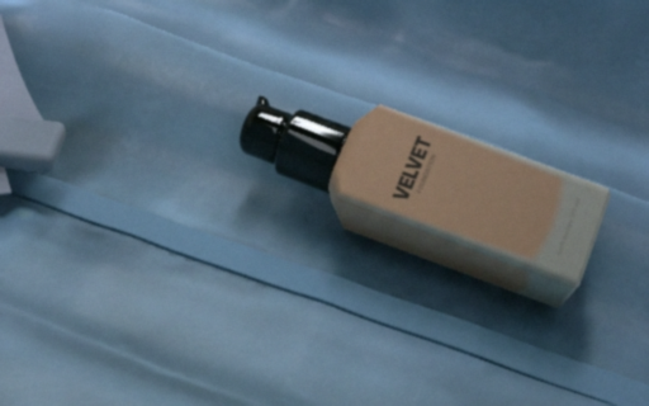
Not the pixel distance, the real one: how far is the foundation bottle at (445, 198) from the spot at (159, 194) in mm? Reply in plain English.
=> They're about 82 mm apart.
depth from camera for the foundation bottle at (445, 198)
Measure in mm. Reply in plain English.
=> Depth: 224 mm.
Could you tell me how far apart the spot at (313, 1) and the spot at (500, 333) really are in mm? Reply in plain English.
=> About 186 mm, straight-line.
depth from camera for the spot at (500, 333)
Measure in mm. Reply in plain English.
=> Maybe 229 mm.
Is distance camera to the spot at (155, 283) smaller than 440 mm? (yes/no)
=> Yes
